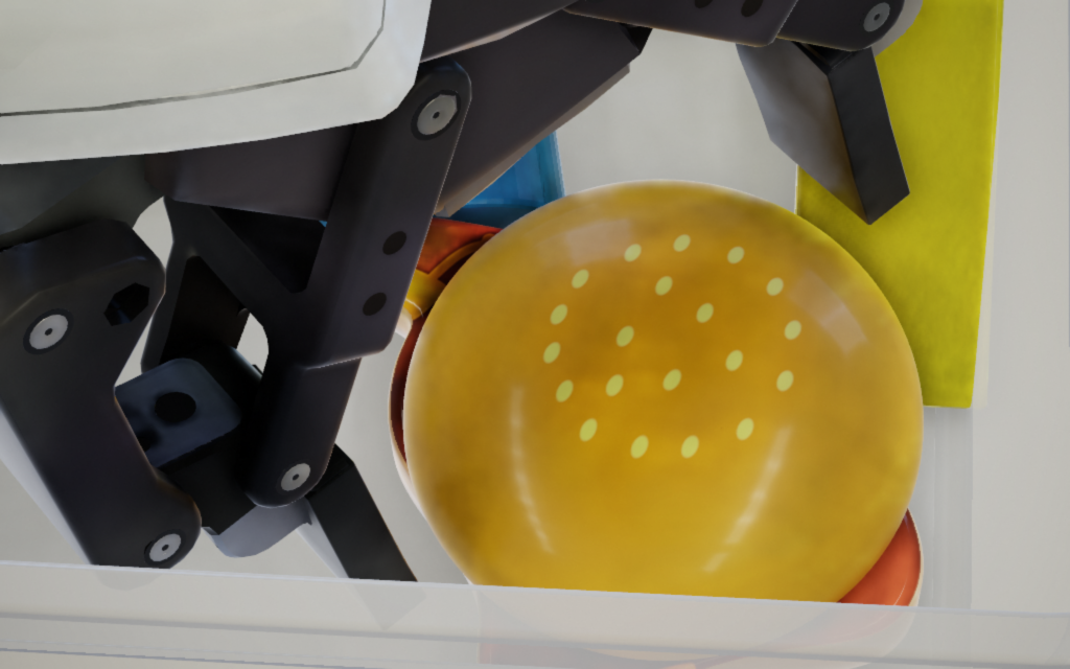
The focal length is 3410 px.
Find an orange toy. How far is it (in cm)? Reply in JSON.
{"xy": [637, 326], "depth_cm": 46.0}
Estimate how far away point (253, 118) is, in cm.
27.0
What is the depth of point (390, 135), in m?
0.381
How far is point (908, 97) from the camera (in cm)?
48.9
